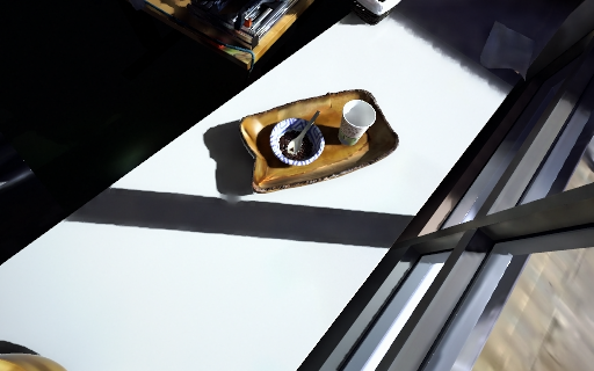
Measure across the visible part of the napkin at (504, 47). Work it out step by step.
True size ≈ 18.0 cm
Endpoints: (486, 42), (531, 56)
Size in pixels = √((531 − 486)² + (56 − 42)²) = 47 px
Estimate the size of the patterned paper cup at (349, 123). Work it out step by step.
True size ≈ 11.7 cm
Endpoints: (338, 136), (368, 103)
Size in pixels = √((368 − 338)² + (136 − 103)²) = 45 px
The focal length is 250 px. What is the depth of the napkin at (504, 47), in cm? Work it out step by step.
Depth = focal length × true size / size in pixels = 250 × 18.0 / 47 = 95.7 cm
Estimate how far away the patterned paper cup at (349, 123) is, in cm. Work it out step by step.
Depth = focal length × true size / size in pixels = 250 × 11.7 / 45 = 65.0 cm
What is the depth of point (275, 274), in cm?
61.0
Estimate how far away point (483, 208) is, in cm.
69.3
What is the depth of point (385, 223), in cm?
67.9
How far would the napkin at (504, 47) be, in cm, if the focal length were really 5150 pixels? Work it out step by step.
Depth = focal length × true size / size in pixels = 5150 × 18.0 / 47 = 1972.3 cm
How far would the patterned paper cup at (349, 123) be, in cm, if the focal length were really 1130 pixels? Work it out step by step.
Depth = focal length × true size / size in pixels = 1130 × 11.7 / 45 = 293.8 cm
